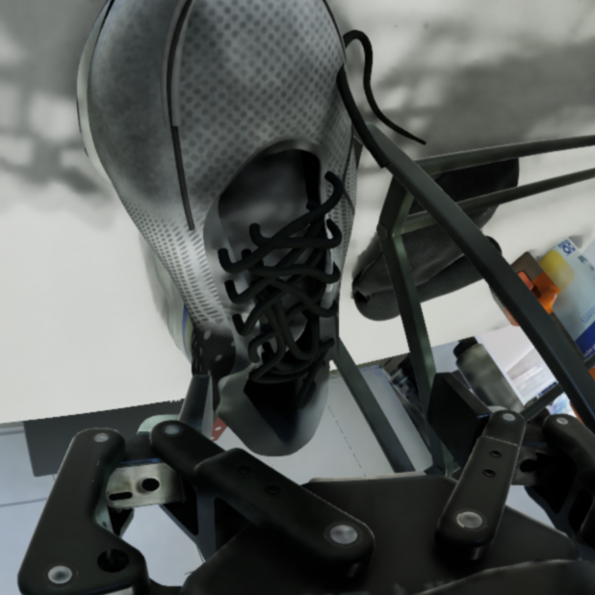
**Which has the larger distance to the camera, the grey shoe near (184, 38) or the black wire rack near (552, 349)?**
black wire rack

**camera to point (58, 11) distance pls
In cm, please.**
10.9

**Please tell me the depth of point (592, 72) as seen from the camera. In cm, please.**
28.1

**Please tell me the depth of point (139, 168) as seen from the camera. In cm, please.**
12.2

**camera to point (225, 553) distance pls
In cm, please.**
7.0

